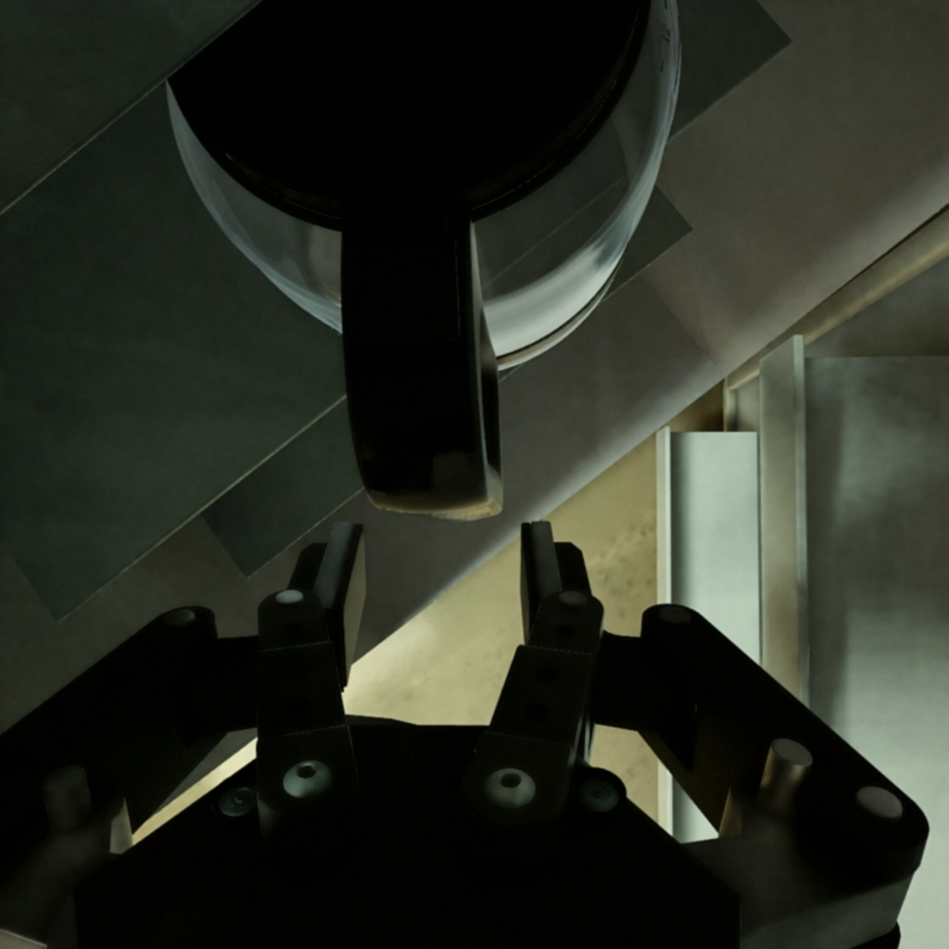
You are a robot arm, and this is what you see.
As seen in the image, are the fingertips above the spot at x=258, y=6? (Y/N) N.
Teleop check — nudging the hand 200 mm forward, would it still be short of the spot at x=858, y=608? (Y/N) N.
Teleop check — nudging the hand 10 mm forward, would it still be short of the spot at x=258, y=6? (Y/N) Y.
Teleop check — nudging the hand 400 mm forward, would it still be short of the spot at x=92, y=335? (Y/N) N.
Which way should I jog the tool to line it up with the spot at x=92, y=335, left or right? Hmm, left.
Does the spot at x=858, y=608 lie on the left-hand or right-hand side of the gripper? The spot at x=858, y=608? right.
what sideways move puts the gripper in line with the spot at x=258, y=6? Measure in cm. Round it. 4 cm left to line up with the spot at x=258, y=6.
